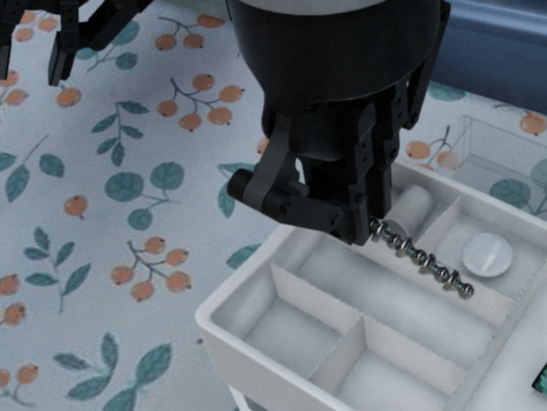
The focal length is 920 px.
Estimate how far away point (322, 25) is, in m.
0.290
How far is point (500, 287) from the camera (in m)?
0.493
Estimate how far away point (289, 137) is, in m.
0.337
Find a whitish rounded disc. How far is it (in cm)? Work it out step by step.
Pixel: (481, 259)
Edges: (461, 254), (512, 254)
Span in pixels = 512 - 461 = 51 px
Physical span ~ 2.7 cm
Distance = focal length * physical span / span in pixels = 920 * 2.7 / 51 = 48.7 cm
